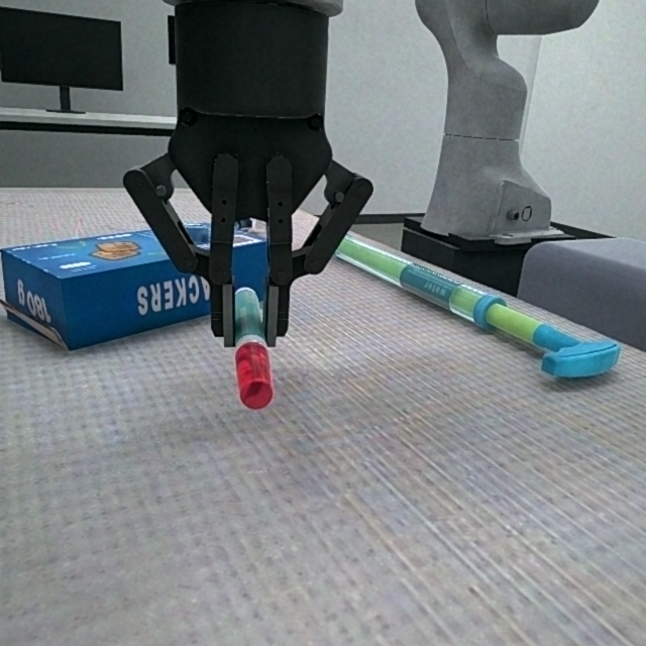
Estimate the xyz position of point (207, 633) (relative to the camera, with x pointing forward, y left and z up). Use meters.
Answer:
(0.218, 0.041, -0.109)

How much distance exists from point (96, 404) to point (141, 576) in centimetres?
15.2

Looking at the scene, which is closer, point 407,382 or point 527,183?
point 407,382

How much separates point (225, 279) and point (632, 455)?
253 mm

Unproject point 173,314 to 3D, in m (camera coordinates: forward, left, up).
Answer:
(0.498, 0.121, 0.007)

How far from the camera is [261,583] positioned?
0.24 meters

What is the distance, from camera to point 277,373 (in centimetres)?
42.7

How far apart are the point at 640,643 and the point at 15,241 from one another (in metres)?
0.72

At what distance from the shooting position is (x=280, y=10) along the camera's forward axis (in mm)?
271

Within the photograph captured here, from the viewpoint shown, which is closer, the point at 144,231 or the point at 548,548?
the point at 548,548

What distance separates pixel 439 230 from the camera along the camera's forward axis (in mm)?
912

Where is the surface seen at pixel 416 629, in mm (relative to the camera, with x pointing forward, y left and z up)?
(226, -34, -112)

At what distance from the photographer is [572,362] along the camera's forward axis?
0.43 metres

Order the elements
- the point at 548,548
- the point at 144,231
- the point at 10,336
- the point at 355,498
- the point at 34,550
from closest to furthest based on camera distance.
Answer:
1. the point at 34,550
2. the point at 548,548
3. the point at 355,498
4. the point at 10,336
5. the point at 144,231

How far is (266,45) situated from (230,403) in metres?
0.21

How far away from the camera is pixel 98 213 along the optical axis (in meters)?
0.92

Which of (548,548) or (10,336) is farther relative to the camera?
(10,336)

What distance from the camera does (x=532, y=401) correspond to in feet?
1.36

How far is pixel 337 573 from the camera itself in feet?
0.82

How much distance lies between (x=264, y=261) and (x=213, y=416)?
230 millimetres

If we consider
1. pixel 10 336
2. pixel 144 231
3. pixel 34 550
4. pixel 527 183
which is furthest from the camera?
pixel 527 183

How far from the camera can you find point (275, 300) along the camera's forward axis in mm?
343
